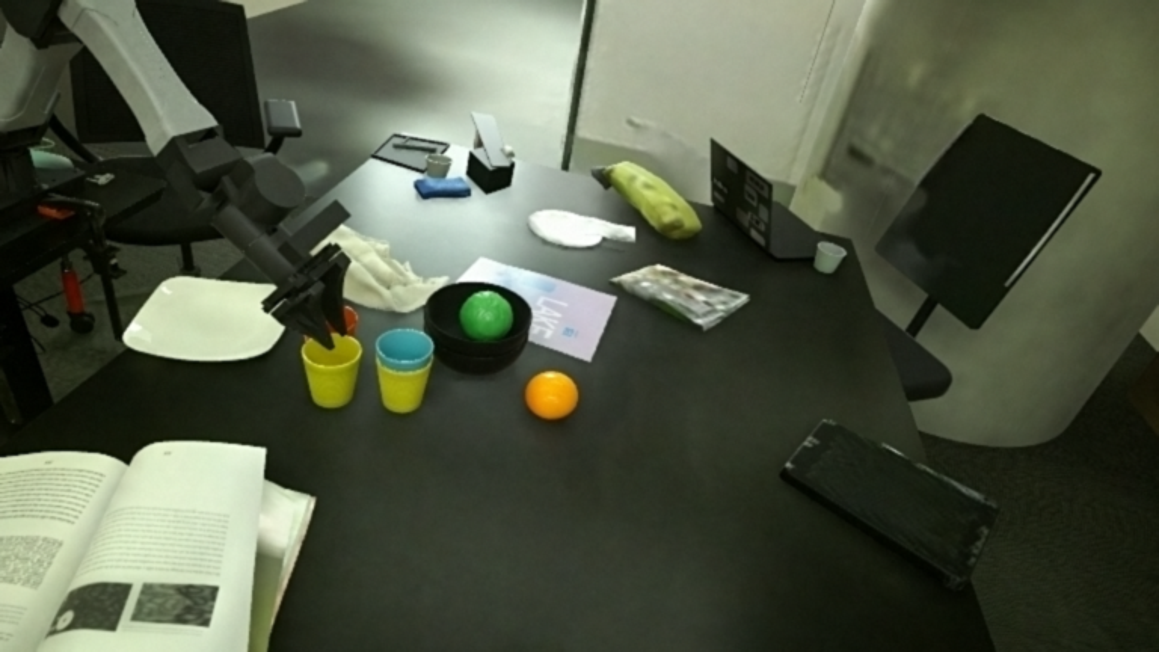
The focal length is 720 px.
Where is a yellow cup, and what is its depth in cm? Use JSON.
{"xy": [408, 396], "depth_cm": 100.2}
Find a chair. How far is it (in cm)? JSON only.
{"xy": [986, 242], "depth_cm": 188.8}
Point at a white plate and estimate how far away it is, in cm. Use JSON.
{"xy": [189, 308], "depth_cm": 112.9}
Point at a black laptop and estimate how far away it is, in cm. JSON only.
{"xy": [767, 225], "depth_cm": 165.2}
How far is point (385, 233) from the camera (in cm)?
144.7
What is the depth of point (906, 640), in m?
0.857
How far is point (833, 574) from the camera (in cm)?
92.2
